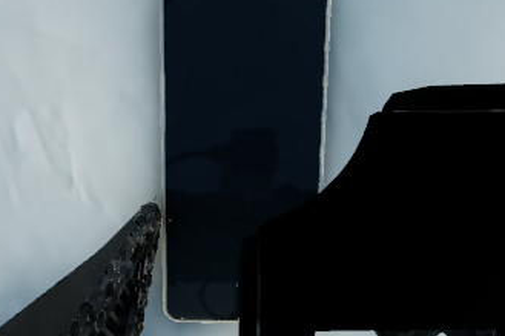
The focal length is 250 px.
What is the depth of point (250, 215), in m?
0.120
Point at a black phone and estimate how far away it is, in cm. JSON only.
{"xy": [278, 29], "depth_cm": 11.3}
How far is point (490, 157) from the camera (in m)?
0.014
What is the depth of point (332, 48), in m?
0.125
